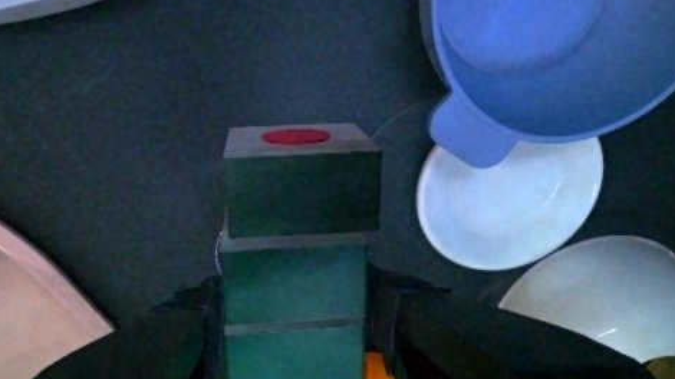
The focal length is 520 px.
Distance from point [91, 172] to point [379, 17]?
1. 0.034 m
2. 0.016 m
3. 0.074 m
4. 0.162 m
4
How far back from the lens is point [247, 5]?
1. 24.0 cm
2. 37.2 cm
1
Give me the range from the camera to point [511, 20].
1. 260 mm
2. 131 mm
1
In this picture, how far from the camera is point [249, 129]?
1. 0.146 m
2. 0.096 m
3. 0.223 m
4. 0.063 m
1
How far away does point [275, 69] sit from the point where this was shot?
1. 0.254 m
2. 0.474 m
1
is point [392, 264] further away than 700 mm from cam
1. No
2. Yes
1
